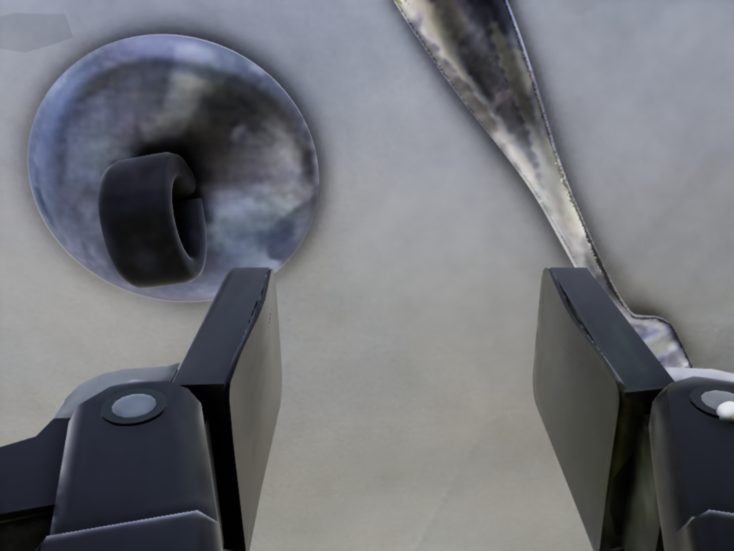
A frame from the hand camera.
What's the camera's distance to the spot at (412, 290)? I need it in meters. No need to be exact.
0.24
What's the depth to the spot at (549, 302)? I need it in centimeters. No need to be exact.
11
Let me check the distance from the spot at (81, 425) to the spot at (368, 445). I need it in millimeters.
210
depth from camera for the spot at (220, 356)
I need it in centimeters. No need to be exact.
9
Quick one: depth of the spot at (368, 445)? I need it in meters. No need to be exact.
0.27
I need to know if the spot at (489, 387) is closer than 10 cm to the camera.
no
